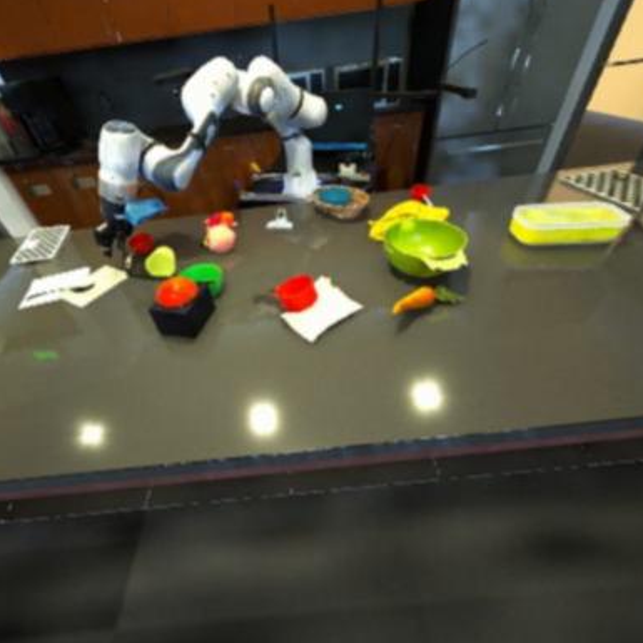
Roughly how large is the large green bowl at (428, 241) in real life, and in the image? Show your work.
Actual size: about 19.6 cm
Edge pixels: (384, 247), (465, 247)
Size in pixels = 465 - 384 = 81 px
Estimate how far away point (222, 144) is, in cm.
252.5
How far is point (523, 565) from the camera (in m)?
1.023
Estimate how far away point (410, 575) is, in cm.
103.3
